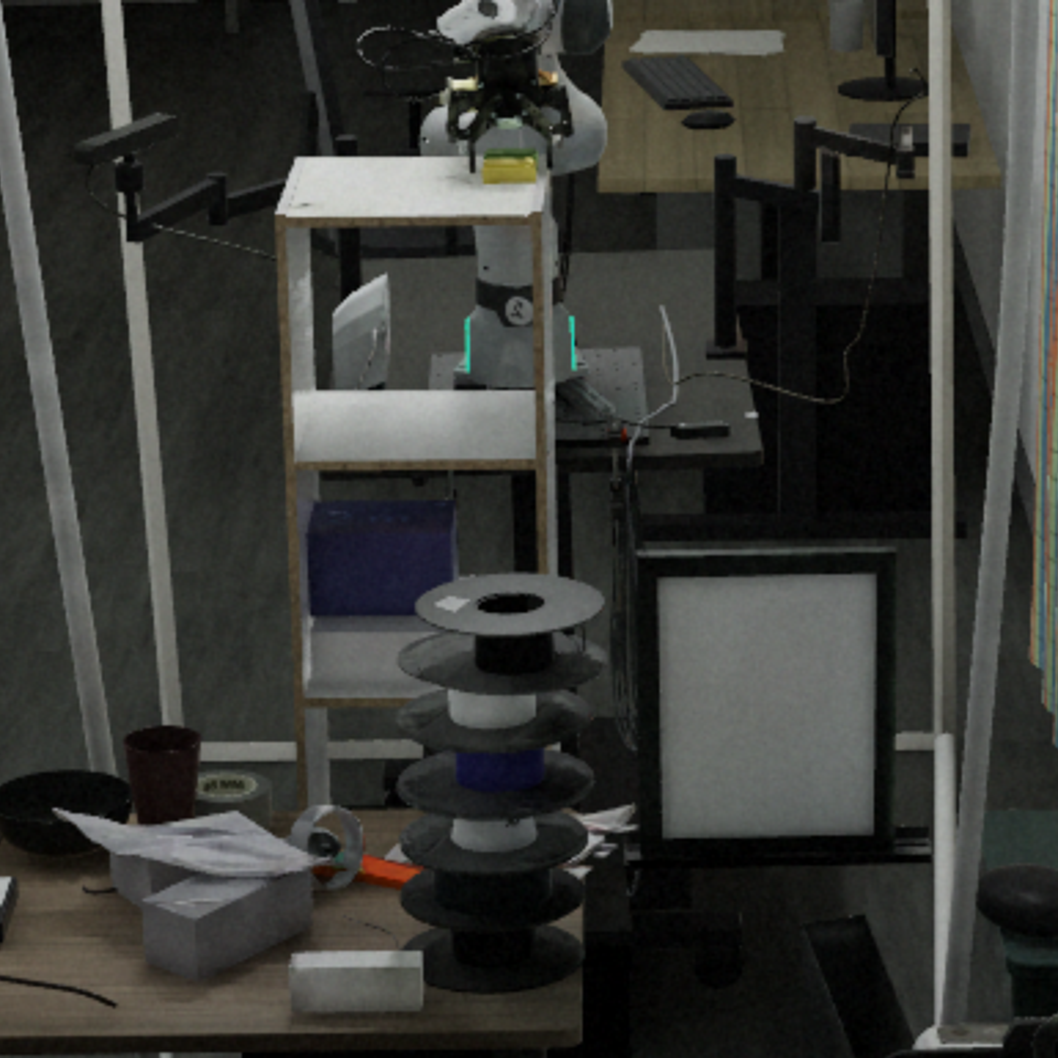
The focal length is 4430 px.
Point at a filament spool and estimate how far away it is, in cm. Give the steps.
Pixel: (490, 834)
Edge pixels: (405, 827), (588, 837)
Apparent size = √((588 - 405)² + (837 - 827)²) = 183 px
True size ≈ 20.0 cm
Depth = focal length × true size / apparent size = 4430 × 20.0 / 183 = 484.2 cm
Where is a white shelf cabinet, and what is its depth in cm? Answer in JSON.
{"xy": [322, 185], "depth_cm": 529.4}
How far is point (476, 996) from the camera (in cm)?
469.6
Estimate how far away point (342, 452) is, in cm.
528.4
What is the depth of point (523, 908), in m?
4.717
